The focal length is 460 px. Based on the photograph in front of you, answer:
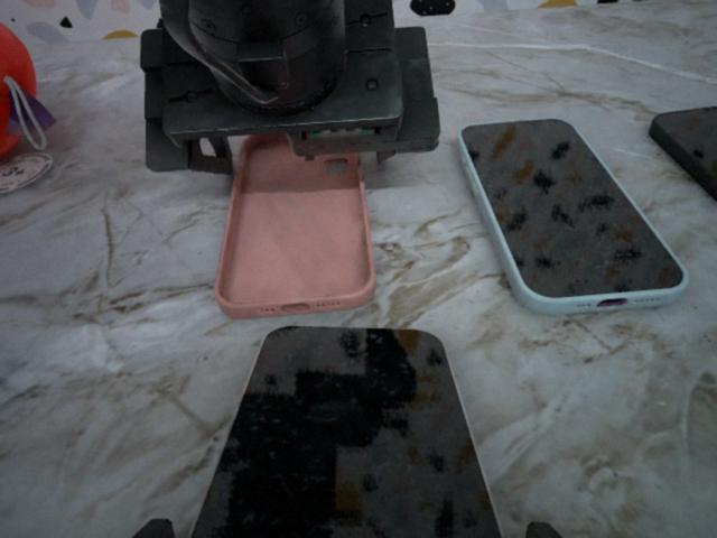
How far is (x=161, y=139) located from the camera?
0.222m

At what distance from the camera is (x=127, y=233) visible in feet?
0.847

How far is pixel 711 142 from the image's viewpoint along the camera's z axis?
10.70 inches

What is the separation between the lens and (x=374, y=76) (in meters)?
0.197

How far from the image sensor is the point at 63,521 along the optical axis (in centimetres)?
15.3

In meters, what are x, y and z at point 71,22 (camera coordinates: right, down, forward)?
(-0.318, -0.273, 0.515)

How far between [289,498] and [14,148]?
0.350m

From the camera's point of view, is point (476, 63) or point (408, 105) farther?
point (476, 63)

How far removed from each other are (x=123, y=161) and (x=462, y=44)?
0.310 meters

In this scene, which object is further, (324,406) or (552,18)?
(552,18)

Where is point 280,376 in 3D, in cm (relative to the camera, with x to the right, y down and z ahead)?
(-2.7, 3.7, 15.9)

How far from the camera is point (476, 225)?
0.811 ft

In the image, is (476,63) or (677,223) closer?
(677,223)

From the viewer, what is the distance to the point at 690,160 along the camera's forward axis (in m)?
0.264

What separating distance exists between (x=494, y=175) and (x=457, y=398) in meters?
0.149

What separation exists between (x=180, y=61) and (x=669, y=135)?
0.907 ft

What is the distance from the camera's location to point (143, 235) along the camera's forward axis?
10.08 inches
